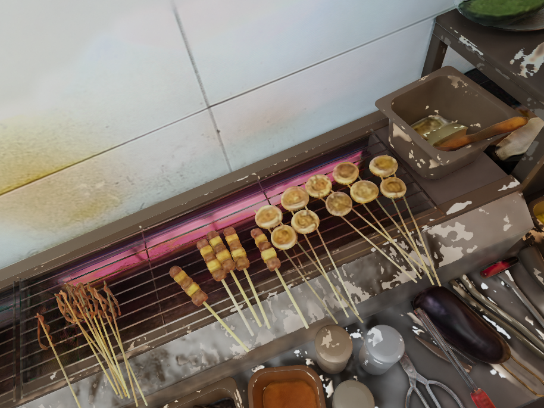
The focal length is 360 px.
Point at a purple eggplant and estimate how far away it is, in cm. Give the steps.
Location: (438, 302)
Edges: (449, 341), (475, 312)
Apparent size = √((475 − 449)² + (341 − 312)²) = 39 px
Physical size ≈ 7.3 cm
Distance from the camera = focal length × physical size / apparent size = 360 × 7.3 / 39 = 67.4 cm
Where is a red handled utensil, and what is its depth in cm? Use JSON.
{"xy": [487, 403], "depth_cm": 57.9}
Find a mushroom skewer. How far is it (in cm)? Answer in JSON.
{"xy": [385, 164], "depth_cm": 64.6}
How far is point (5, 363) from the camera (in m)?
0.798
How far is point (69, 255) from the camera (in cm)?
71.3
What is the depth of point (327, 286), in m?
0.607
